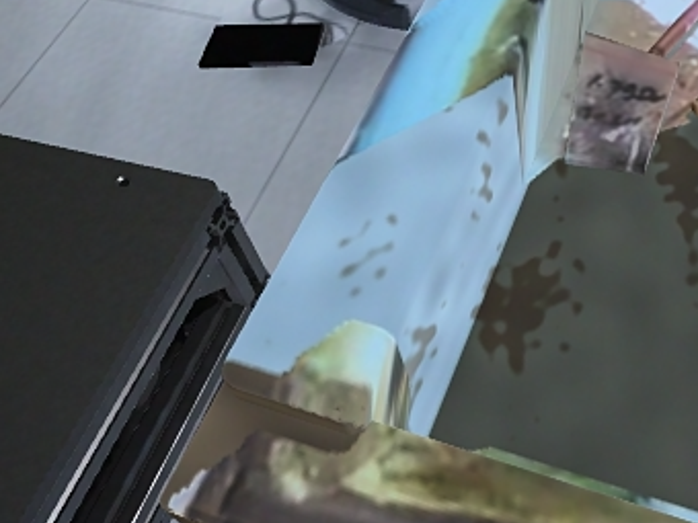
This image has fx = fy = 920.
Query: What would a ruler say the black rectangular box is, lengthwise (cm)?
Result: Approximately 14.7 cm.
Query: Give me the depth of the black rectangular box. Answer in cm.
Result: Approximately 115.1 cm.
